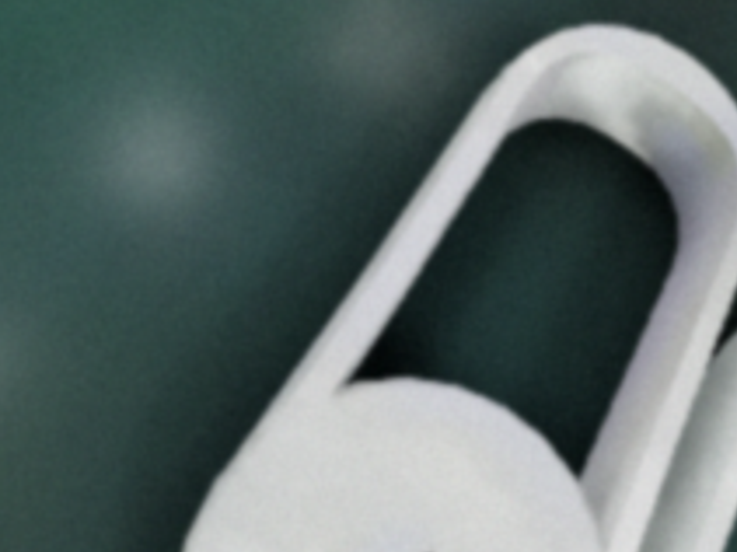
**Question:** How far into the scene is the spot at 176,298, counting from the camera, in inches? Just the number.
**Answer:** 6

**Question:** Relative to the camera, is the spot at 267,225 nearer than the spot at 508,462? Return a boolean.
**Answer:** false

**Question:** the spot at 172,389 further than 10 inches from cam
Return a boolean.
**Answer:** false

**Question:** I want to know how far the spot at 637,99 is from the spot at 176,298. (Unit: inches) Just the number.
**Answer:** 4

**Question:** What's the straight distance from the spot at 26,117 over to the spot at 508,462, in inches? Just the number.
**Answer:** 4

